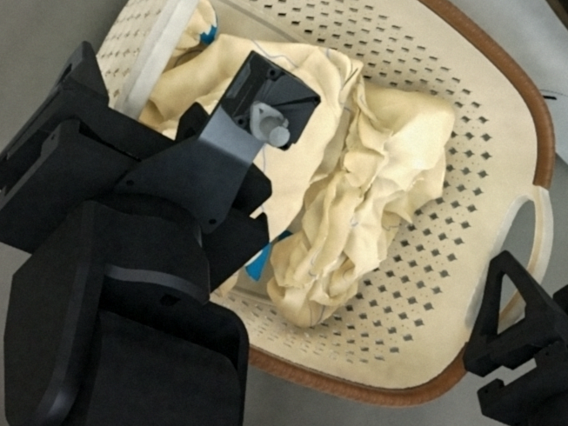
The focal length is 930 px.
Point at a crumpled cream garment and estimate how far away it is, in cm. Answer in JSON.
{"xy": [356, 229], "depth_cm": 60.1}
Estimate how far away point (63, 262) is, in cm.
32.9
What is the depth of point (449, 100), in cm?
65.9
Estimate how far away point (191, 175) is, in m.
0.361
